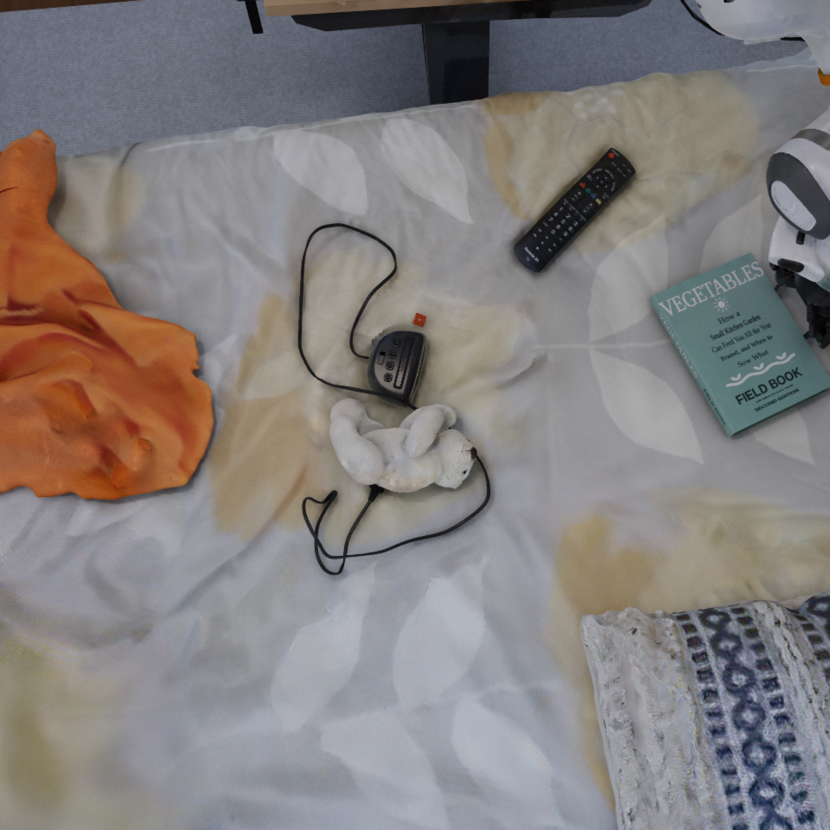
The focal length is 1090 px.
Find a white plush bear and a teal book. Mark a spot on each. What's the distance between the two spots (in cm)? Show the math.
White plush bear: pixel (357, 449), depth ≈ 133.9 cm
Teal book: pixel (750, 320), depth ≈ 146.9 cm
Difference across the image ≈ 53.9 cm
Depth difference = 146.9 - 133.9 = 13.0 cm
Distance = √(difference across the image² + depth difference²) = √(53.9² + 13.0²) = 55.4 cm
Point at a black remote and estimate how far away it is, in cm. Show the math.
Position in the image: (567, 217)
Opposite edges: (522, 263), (625, 157)
Span in the image = √((625 - 522)² + (263 - 157)²) = 148 px
Actual span ≈ 21.6 cm
Distance from the camera = focal length · actual span / span in the image = 1090 · 21.6 / 148 = 159.1 cm
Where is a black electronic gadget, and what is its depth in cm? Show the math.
Position in the image: (386, 374)
Opposite edges: (370, 356), (421, 369)
Span in the image = √((421 - 370)² + (369 - 356)²) = 53 px
Actual span ≈ 7.0 cm
Distance from the camera = focal length · actual span / span in the image = 1090 · 7.0 / 53 = 144.0 cm
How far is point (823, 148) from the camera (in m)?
1.209
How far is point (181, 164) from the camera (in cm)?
150.6
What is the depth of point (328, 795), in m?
1.293
